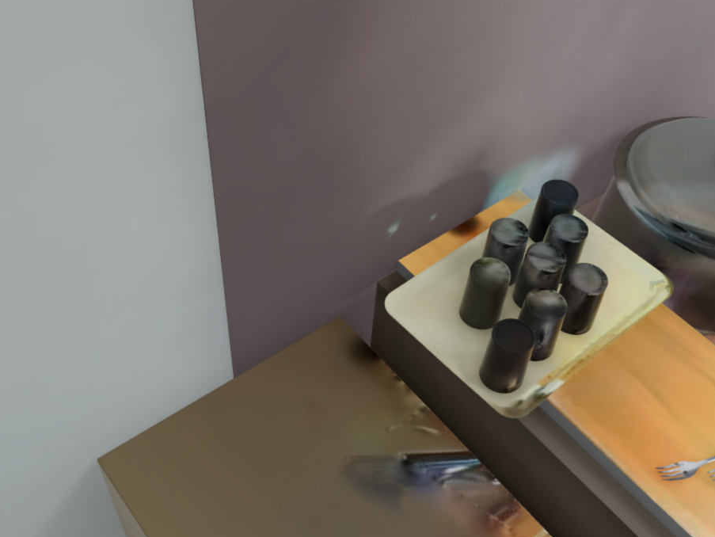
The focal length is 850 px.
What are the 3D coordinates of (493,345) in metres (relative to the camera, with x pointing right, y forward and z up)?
(0.202, 1.252, -0.114)

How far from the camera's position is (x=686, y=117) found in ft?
5.749

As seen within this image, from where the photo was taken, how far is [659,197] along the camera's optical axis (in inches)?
60.87

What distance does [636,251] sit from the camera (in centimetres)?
160.9

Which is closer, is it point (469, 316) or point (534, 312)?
point (534, 312)

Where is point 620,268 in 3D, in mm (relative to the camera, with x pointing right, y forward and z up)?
(463, 1496, -1)

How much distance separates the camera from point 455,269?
147.5 centimetres

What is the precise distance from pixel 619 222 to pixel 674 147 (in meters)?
0.171

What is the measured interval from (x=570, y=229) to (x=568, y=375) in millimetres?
247

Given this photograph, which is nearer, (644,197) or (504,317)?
(504,317)

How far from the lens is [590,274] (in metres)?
1.345

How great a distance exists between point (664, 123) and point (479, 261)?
59.7 cm

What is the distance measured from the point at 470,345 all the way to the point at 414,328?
9.5cm

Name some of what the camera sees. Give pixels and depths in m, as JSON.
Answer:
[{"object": "black cup", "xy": [505, 340], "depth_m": 1.251}, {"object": "fork", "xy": [690, 467], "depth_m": 1.246}]

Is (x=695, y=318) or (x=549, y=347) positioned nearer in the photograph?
(x=549, y=347)

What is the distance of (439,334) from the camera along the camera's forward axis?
1380 millimetres

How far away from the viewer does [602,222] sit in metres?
1.706

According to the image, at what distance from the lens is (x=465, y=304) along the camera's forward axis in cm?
137.1
